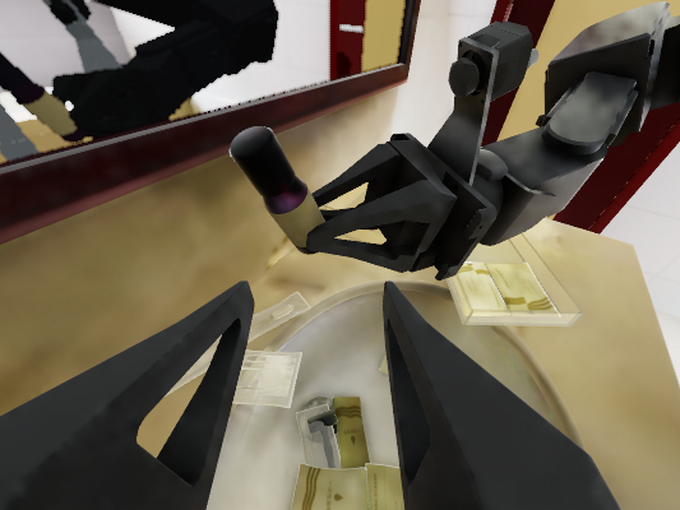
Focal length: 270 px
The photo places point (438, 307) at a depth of 0.434 meters.
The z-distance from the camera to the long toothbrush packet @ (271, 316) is 0.339 meters.
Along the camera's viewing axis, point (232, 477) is 0.314 meters out.
